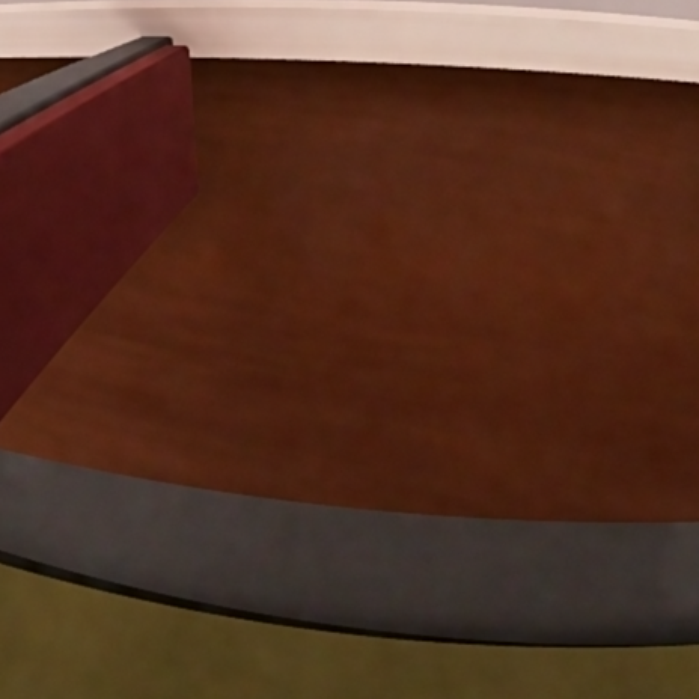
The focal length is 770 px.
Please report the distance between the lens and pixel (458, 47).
I'd estimate 9 centimetres.
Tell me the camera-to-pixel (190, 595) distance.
Approximately 2 centimetres.
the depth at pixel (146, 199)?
Its depth is about 9 centimetres.
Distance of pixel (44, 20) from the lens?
Maybe 9 centimetres.
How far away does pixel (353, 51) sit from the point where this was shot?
10 centimetres.
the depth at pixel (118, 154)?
Somewhere near 8 centimetres.
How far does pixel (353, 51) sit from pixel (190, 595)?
Looks like 9 centimetres.
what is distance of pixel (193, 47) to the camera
Approximately 10 centimetres.
